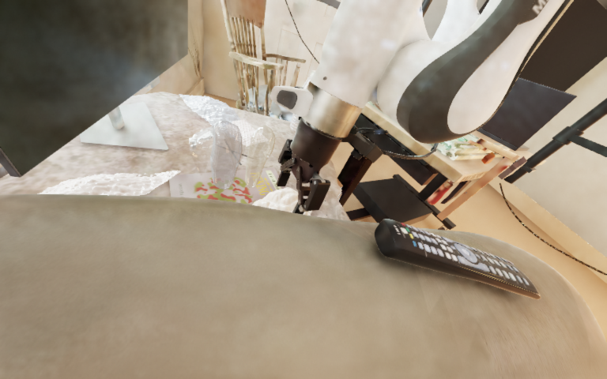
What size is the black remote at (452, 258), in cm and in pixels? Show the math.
Actual size ≈ 19.4 cm
Edges: (374, 234), (531, 282)
Size in pixels = √((531 − 374)² + (282 − 234)²) = 164 px
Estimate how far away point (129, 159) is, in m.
0.378
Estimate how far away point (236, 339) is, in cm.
11.8
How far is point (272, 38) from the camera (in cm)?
174.8
